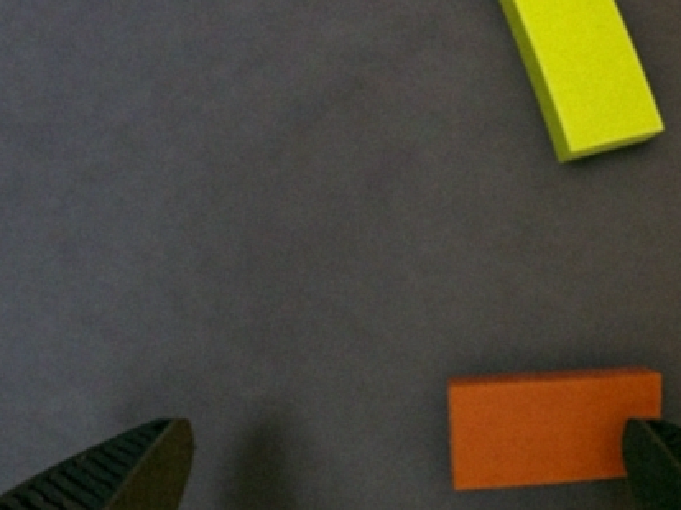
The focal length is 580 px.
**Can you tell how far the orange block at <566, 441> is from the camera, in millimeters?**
135 mm, roughly.

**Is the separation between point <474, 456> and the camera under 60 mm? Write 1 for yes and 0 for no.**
0

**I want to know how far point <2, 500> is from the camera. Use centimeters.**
That's 8.4 cm.

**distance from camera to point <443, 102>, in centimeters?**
Estimated at 15.7 cm.

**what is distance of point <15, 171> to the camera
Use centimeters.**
Depth: 17.5 cm.

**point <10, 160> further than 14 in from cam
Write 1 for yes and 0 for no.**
0

